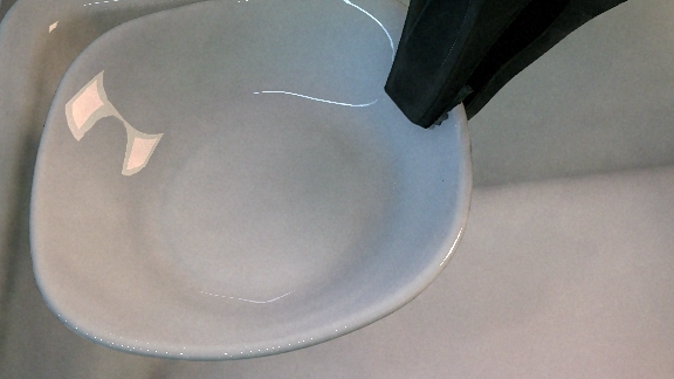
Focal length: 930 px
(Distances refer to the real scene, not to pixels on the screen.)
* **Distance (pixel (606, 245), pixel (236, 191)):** 9 in
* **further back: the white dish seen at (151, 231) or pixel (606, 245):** pixel (606, 245)
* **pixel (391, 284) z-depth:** 9 in
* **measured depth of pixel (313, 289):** 10 in
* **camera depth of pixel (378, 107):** 11 in
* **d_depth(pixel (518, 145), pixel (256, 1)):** 6 in
